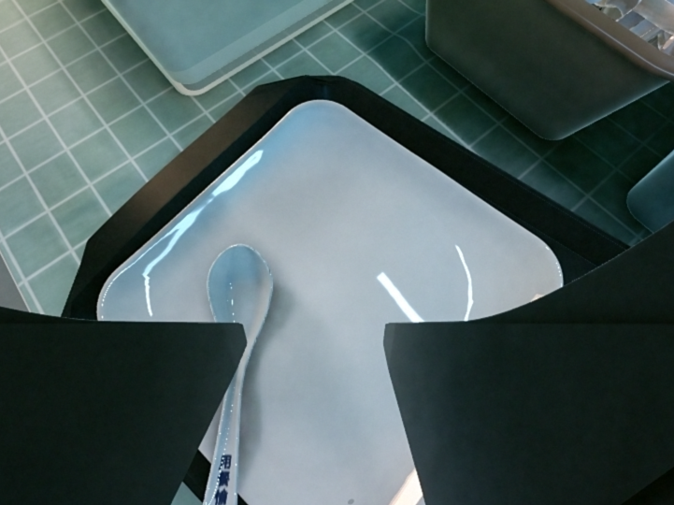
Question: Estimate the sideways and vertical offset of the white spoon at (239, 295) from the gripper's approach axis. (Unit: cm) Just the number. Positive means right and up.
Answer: -5.9, -2.8

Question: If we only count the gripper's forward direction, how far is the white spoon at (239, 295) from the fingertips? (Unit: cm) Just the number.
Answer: 6.6

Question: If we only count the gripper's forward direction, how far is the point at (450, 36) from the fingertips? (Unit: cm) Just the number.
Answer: 21.7

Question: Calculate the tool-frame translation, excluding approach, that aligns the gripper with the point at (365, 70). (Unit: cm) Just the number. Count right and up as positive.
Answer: 3.7, 12.2

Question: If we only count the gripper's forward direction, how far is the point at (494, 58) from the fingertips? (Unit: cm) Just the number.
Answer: 18.4

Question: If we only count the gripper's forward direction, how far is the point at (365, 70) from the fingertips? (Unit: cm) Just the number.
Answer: 23.2

